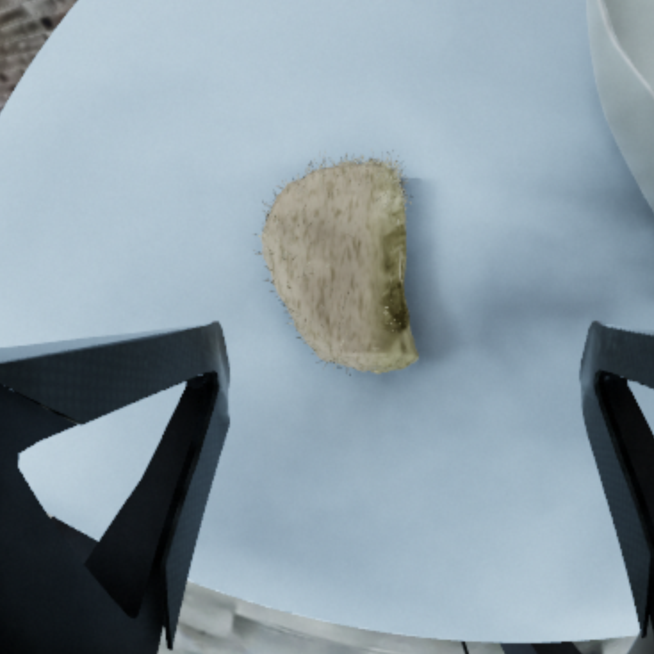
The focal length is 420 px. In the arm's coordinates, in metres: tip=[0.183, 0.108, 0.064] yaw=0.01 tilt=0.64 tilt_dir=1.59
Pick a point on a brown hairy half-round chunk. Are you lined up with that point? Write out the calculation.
Brown hairy half-round chunk: pixel (316, 264)
Spot straight below the gripper: (397, 380)
Offset right in the image ≈ -0.031 m
Offset up in the image ≈ 0.040 m
Image right, in the arm's axes = (cos(yaw), sin(yaw)) = (cos(0.01), sin(0.01)) = (1.000, 0.010)
Image up, in the arm's axes = (-sin(yaw), cos(yaw)) = (-0.010, 1.000)
Move = offset right * image right + offset up * image up = -0.031 * (1.000, 0.010) + 0.040 * (-0.010, 1.000) = (-0.031, 0.040) m
New position = tip + move = (0.183, 0.108) + (-0.031, 0.040) = (0.152, 0.148) m
Length of the move = sqrt((-0.031)^2 + 0.040^2) = 0.051 m
Lined up (within 0.02 m)? 0.051 >= 0.02, so no
